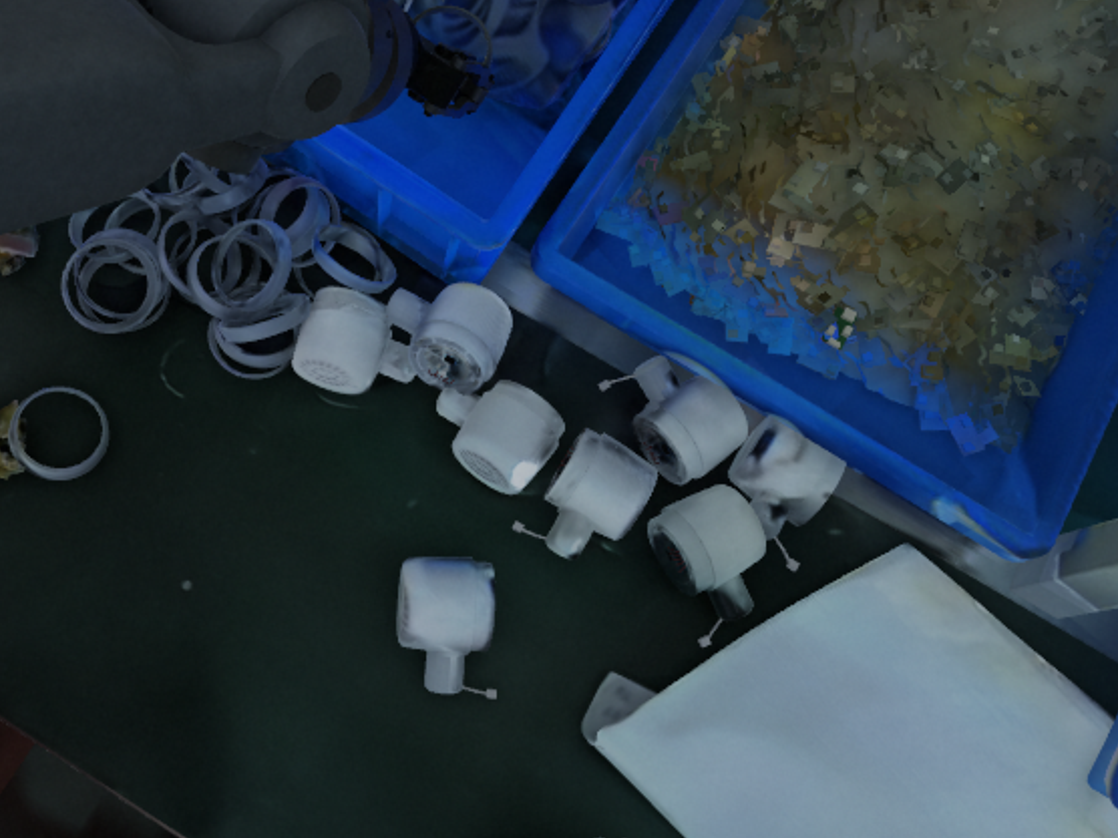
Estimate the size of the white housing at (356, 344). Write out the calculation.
Actual size ≈ 7.5 cm
Endpoints: (299, 328), (407, 359)
Size in pixels = sqrt((407 - 299)^2 + (359 - 328)^2) = 112 px
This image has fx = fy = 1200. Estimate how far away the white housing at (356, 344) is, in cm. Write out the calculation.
Distance = focal length * actual size / size in pixels = 1200 * 7.5 / 112 = 80.4 cm
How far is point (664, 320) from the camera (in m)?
0.774
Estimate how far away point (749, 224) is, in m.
0.829
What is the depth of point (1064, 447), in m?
0.779
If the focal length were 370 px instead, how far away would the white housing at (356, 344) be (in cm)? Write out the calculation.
Distance = focal length * actual size / size in pixels = 370 * 7.5 / 112 = 24.8 cm
